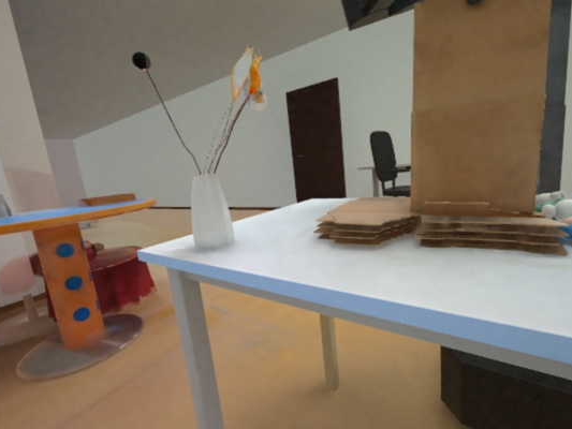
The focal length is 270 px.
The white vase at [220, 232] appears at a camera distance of 444mm.
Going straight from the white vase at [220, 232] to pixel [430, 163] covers 346mm.
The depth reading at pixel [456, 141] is 382mm.
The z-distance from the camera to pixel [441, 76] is 378mm.
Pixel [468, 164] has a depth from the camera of 381mm.
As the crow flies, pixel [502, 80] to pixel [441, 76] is 74mm.
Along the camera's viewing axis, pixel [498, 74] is 347mm out.
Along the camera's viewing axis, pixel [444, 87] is 377mm out.
